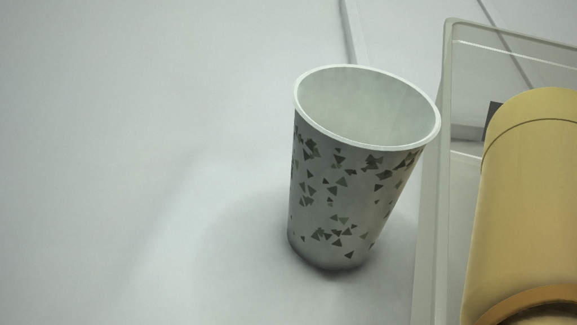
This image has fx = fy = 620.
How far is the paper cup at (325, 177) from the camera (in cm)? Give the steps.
Physical size ≈ 12.7 cm
Opposite edges: (289, 243), (386, 71)
Size in the image = √((386 − 289)² + (243 − 71)²) = 197 px
Depth = focal length × physical size ÷ size in the image = 620 × 12.7 ÷ 197 = 40.0 cm
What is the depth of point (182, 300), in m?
0.37
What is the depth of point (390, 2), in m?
0.74
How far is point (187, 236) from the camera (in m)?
0.41
